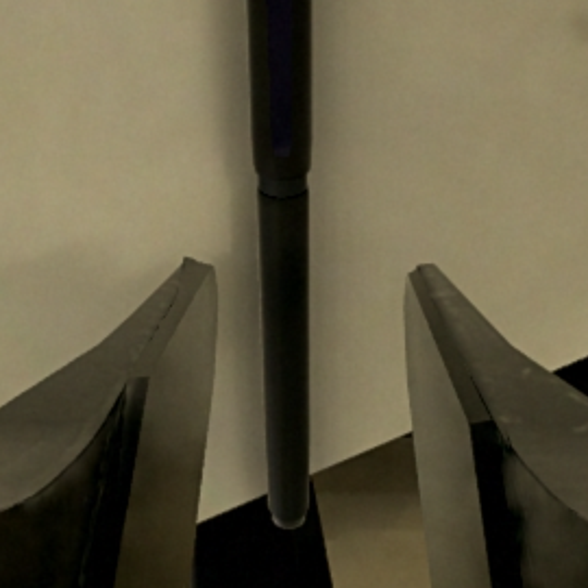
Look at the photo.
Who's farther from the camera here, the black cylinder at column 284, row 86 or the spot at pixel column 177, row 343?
The black cylinder at column 284, row 86.
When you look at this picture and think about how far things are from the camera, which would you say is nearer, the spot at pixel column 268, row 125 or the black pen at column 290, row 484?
The spot at pixel column 268, row 125.
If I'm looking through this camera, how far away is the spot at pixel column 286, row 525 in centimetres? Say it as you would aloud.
Twenty-two centimetres.
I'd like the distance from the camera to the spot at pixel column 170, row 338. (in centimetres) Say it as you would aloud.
Eleven centimetres.
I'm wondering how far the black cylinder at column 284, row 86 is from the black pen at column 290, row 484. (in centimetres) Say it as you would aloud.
Ten centimetres.
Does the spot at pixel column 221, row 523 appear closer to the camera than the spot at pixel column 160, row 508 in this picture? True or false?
False.
